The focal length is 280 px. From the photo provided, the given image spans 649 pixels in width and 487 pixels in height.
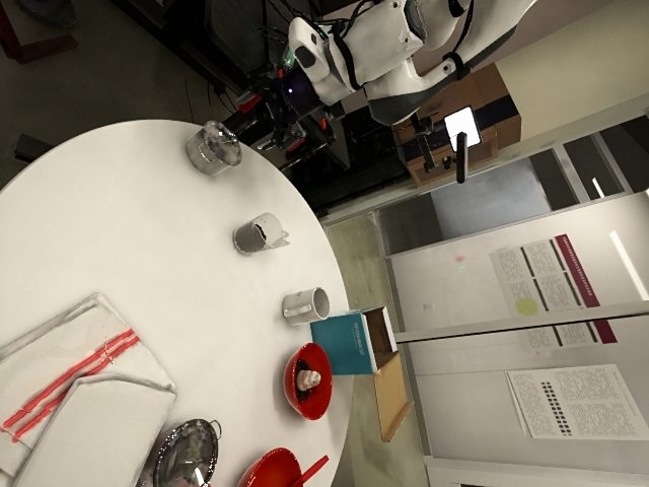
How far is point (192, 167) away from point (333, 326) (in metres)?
0.514

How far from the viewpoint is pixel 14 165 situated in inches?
35.64

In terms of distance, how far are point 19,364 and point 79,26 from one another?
158.6 centimetres

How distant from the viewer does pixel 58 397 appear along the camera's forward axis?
1.037ft

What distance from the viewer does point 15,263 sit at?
1.068 feet

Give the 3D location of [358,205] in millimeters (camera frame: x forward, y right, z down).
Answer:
(2436, 296, -331)

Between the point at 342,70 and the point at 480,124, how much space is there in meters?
1.654

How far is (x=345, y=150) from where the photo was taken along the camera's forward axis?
104.1 cm

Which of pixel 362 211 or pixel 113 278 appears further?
pixel 362 211

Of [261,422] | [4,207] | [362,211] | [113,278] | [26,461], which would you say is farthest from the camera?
[362,211]

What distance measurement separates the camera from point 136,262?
0.440 m

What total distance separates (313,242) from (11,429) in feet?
2.428

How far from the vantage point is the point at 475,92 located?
1.795m

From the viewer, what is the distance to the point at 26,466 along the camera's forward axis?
279 millimetres

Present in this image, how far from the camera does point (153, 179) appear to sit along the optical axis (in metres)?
0.504

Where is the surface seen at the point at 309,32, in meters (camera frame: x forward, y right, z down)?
(0.425, -0.022, -0.320)

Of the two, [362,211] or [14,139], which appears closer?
[14,139]
